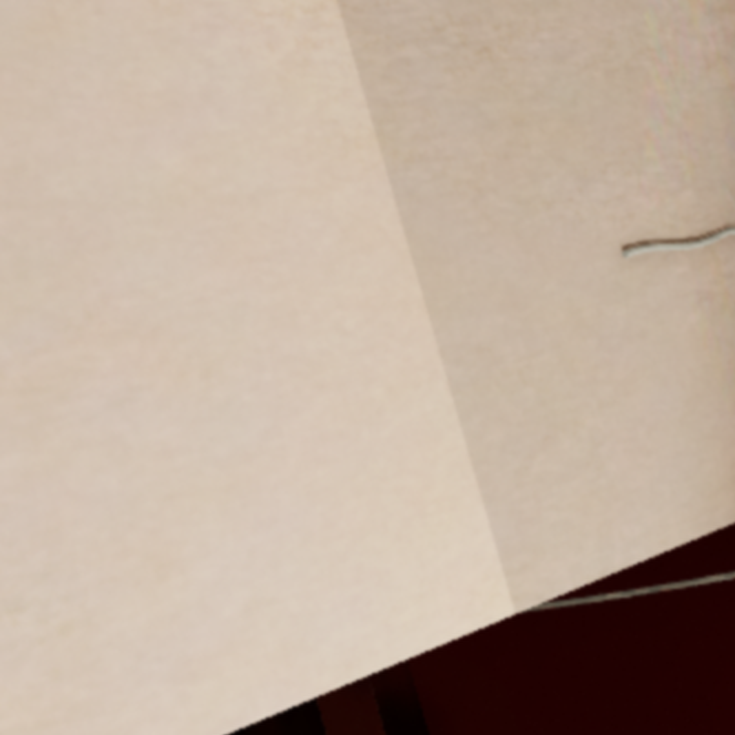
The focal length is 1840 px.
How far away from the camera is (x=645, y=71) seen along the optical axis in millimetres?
1036

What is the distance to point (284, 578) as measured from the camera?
78.2 centimetres

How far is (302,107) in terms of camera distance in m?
0.851

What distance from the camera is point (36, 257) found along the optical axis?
0.738 metres

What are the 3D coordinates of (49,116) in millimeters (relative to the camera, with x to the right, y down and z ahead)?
(-127, -101, 757)

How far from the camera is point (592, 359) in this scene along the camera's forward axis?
947mm

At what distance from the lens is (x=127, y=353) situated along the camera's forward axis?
756 millimetres

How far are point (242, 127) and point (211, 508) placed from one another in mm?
175

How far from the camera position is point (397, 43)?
2.966 ft

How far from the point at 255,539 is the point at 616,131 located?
14.02 inches

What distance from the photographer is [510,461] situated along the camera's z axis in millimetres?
889

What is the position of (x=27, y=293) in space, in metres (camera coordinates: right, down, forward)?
(-0.131, -0.029, 0.731)

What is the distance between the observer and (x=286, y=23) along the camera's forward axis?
0.857 metres

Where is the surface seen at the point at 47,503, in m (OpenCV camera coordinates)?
(-0.121, 0.052, 0.715)

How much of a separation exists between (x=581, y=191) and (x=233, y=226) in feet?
0.788

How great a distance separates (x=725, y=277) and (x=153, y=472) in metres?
0.422

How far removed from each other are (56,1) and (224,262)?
128 millimetres

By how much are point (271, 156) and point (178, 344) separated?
109 millimetres
